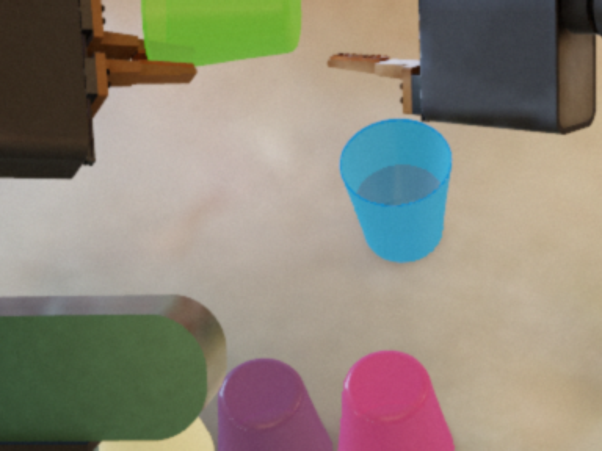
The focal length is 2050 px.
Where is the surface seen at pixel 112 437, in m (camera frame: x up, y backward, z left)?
(-0.070, -0.674, 0.062)

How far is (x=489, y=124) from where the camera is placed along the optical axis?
113.7 cm

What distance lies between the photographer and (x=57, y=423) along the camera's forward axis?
675 millimetres

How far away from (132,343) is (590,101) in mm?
530

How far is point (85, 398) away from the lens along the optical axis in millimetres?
673

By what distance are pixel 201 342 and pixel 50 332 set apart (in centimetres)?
4.9

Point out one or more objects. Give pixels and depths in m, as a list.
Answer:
- blue plastic cup (406, 193): 1.460 m

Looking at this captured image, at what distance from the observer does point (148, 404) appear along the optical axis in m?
0.671

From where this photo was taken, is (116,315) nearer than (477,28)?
Yes

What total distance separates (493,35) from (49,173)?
0.851 ft

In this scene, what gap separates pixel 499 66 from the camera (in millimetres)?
1123

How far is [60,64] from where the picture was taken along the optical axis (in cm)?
114.5

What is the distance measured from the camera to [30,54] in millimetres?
1141

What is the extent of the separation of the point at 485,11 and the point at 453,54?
3.2 cm

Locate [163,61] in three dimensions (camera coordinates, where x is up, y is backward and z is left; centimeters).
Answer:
(9.5, -119.0, 8.0)

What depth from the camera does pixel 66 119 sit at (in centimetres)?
113.4

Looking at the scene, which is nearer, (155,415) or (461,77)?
(155,415)
